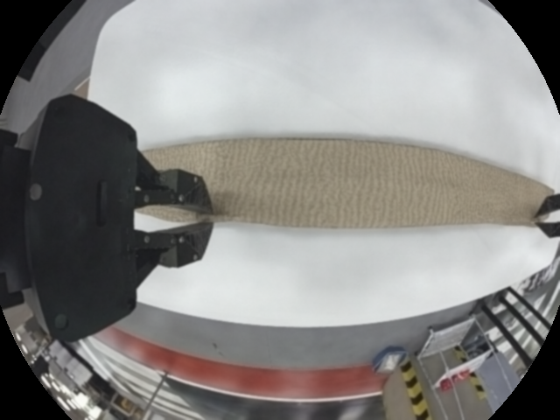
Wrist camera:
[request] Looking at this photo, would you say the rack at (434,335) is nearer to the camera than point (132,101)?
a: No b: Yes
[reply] a
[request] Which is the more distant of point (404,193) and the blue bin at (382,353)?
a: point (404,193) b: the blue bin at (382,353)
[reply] b
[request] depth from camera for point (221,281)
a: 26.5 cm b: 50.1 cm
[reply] a
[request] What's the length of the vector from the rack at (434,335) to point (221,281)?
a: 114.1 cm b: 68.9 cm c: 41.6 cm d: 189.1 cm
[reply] d
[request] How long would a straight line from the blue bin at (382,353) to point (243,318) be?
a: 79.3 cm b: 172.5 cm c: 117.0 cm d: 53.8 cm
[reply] b
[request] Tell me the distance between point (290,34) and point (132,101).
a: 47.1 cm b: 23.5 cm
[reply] b
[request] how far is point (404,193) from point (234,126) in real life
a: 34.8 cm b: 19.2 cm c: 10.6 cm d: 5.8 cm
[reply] b
